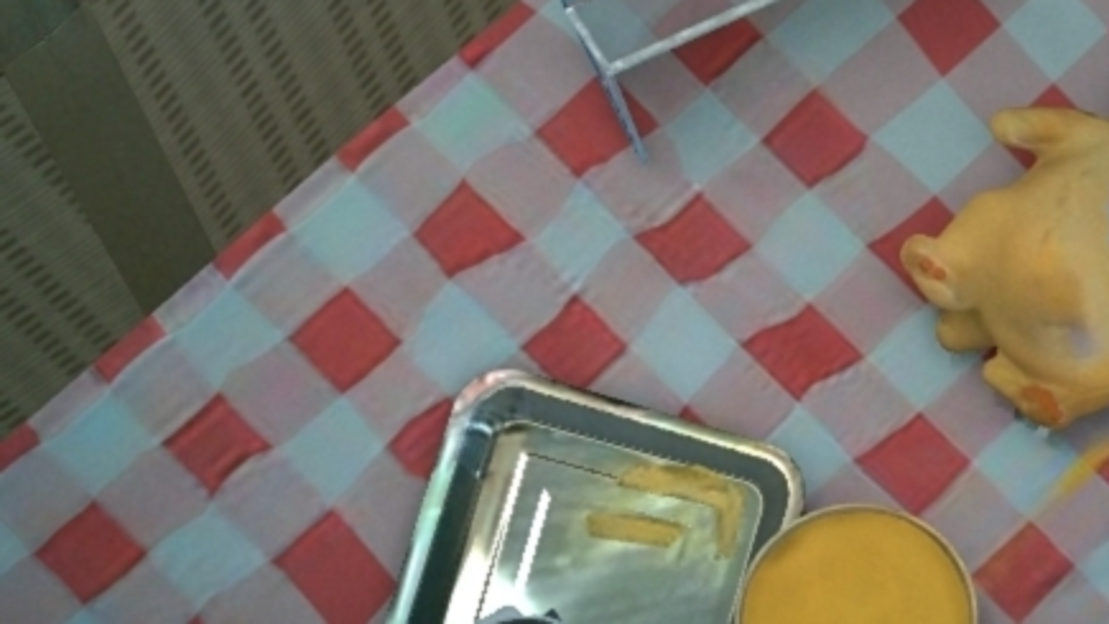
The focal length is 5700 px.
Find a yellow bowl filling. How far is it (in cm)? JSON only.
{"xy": [789, 571], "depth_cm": 275.5}
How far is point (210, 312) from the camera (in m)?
2.89
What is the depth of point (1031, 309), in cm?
275.2
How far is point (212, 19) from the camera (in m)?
3.20
